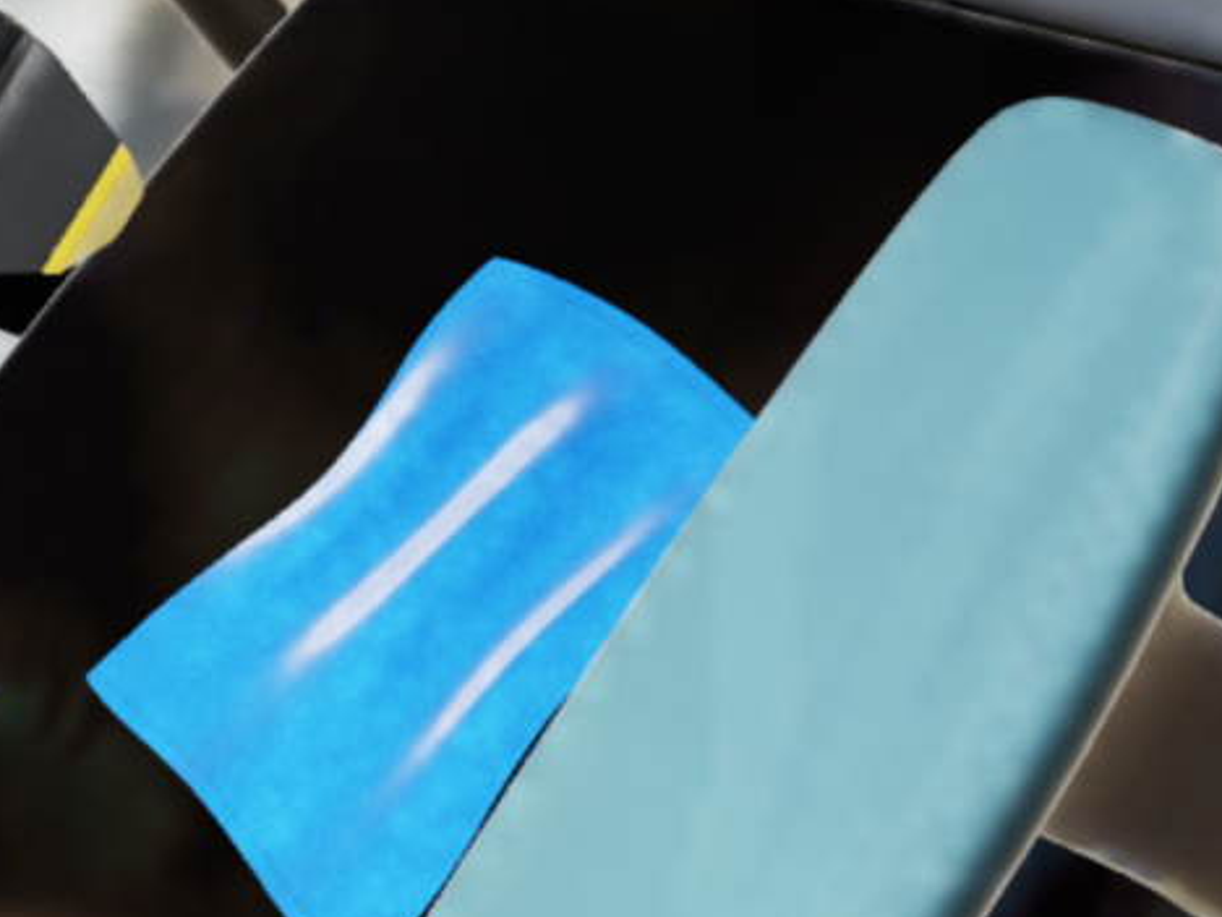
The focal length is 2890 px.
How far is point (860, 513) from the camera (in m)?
0.525
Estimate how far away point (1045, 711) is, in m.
0.484
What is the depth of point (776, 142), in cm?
93.0
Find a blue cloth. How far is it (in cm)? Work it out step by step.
Position in the image: (330, 688)
Edge pixels: (222, 827), (681, 352)
Apparent size = √((681 - 222)² + (827 - 352)²) = 661 px
Physical size ≈ 20.0 cm
Distance = focal length × physical size / apparent size = 2890 × 20.0 / 661 = 87.4 cm
